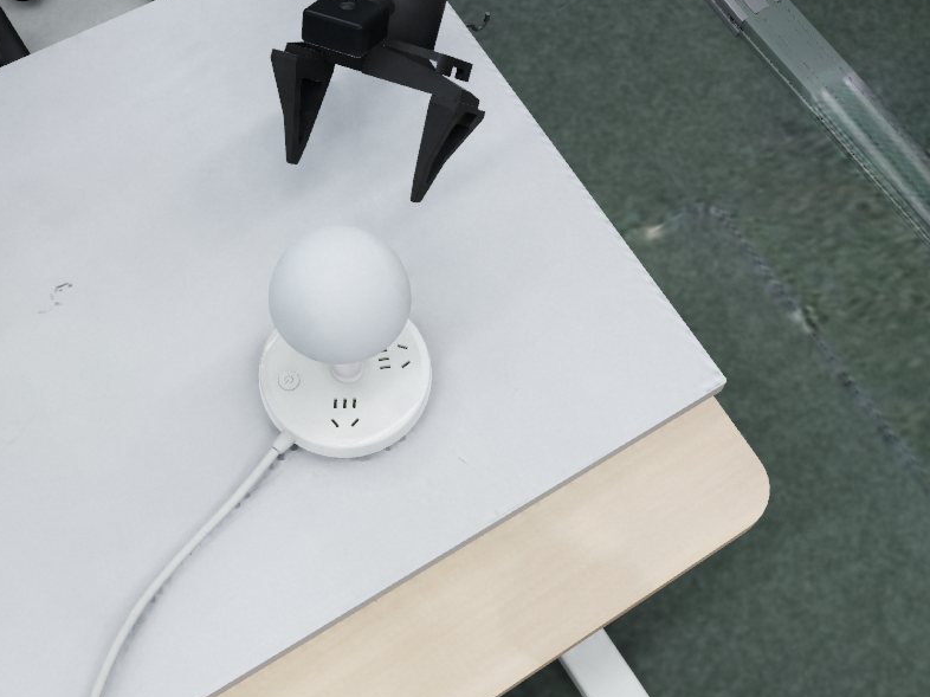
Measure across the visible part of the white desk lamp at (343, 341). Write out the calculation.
Actual span ≈ 11.0 cm
Opposite edges: (266, 341), (424, 341)
Span in pixels = 424 - 266 = 158 px
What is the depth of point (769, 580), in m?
1.778
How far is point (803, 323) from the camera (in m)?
1.917
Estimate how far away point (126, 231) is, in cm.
114.1
